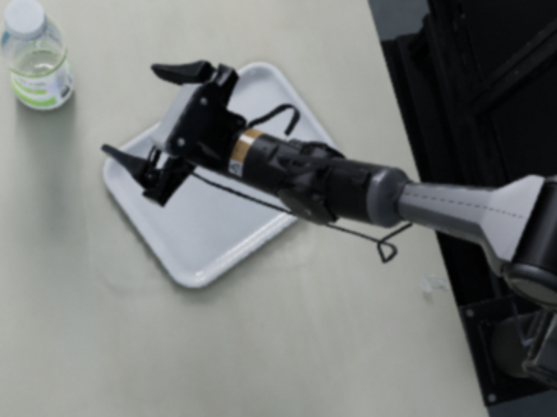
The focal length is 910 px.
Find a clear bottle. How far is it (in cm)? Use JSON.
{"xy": [54, 81], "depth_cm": 103.0}
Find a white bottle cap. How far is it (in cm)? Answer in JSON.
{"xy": [25, 11], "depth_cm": 90.1}
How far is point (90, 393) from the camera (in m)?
1.041
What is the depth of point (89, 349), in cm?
105.2
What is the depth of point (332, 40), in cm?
120.4
